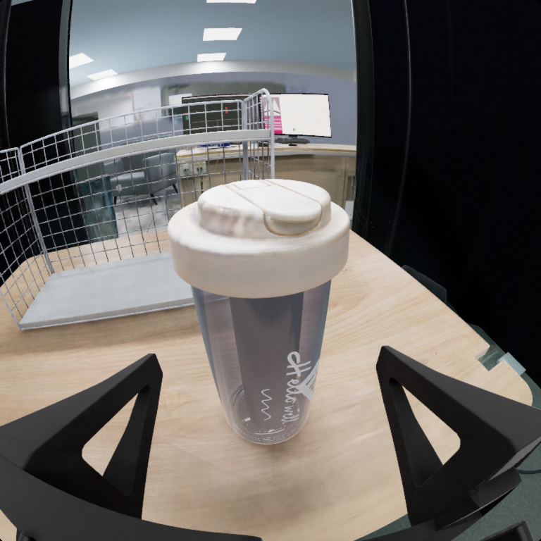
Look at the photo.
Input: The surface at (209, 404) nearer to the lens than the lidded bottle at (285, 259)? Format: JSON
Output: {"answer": false}
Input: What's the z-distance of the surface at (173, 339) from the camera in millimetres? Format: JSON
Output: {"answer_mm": 276}
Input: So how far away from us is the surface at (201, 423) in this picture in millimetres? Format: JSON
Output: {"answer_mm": 190}
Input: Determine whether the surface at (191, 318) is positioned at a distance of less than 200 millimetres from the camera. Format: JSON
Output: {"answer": false}
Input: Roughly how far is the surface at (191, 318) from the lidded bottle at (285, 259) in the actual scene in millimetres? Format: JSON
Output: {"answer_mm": 253}
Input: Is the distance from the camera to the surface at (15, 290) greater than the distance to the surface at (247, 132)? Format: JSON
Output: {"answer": true}
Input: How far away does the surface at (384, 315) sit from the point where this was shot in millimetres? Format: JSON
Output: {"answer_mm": 305}
